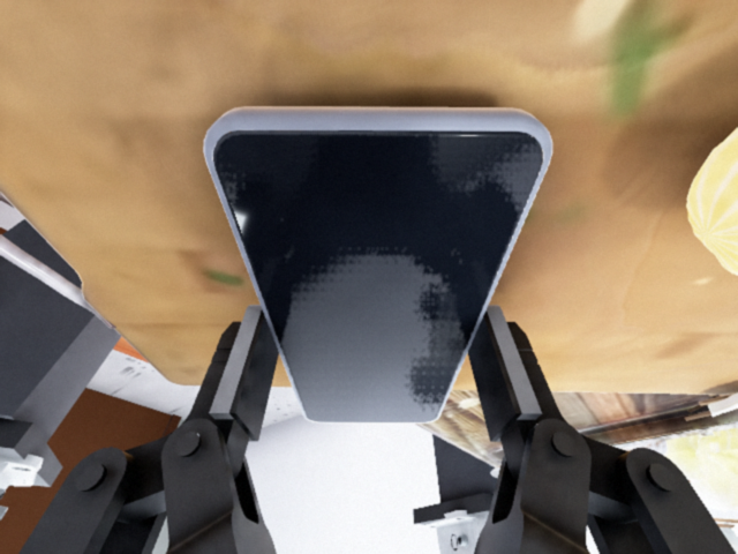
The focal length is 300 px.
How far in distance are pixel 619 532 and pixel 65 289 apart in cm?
20.5

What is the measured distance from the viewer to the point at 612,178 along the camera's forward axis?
85mm

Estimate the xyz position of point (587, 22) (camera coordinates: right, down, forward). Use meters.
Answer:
(0.045, -0.052, 0.062)

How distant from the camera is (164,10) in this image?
0.06 metres

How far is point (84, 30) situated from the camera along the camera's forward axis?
6.4 centimetres

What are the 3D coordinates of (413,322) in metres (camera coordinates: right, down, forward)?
(0.014, 0.015, 0.097)

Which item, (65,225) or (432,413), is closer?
(65,225)

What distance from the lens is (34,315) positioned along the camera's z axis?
1.137 ft

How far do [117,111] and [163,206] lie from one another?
27 mm

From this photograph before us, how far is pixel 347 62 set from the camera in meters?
0.07

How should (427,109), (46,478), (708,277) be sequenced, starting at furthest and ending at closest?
(46,478) > (708,277) > (427,109)

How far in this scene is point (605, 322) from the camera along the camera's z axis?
132 millimetres

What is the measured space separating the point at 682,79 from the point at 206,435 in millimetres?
136

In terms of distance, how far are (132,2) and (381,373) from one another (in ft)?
0.40

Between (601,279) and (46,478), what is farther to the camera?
(46,478)

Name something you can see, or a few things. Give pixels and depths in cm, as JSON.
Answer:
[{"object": "phone", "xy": [341, 212], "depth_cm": 6.8}]

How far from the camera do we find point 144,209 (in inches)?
3.76

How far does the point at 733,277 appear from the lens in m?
0.11
